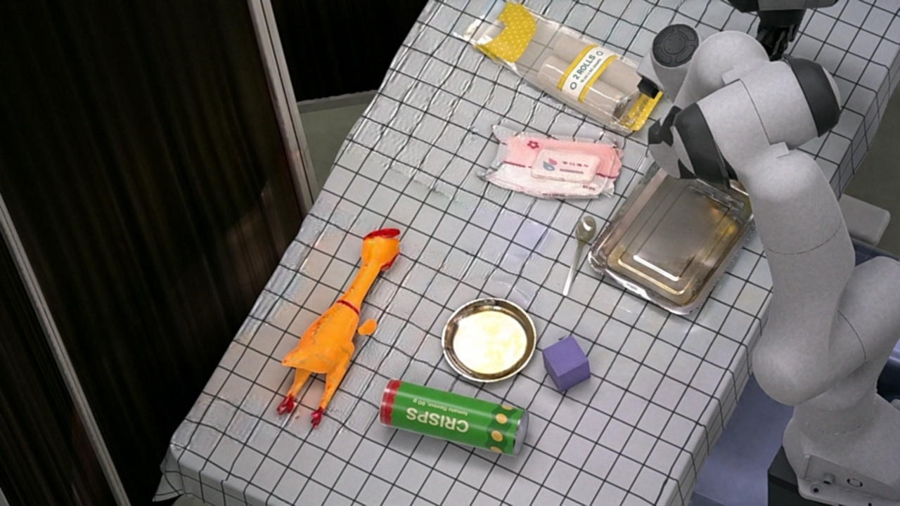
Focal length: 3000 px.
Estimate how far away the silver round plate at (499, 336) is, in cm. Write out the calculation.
True size ≈ 13.9 cm
Edges: (442, 340), (536, 340)
Size in the image = 536 − 442 = 94 px
Depth = focal length × true size ÷ size in the image = 3000 × 13.9 ÷ 94 = 443.6 cm
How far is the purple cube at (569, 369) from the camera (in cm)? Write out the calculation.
True size ≈ 7.1 cm
Edges: (555, 343), (577, 384)
Size in the image = √((577 − 555)² + (384 − 343)²) = 47 px
Depth = focal length × true size ÷ size in the image = 3000 × 7.1 ÷ 47 = 453.2 cm
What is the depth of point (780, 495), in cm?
432.7
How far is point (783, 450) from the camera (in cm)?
426.5
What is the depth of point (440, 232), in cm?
453.5
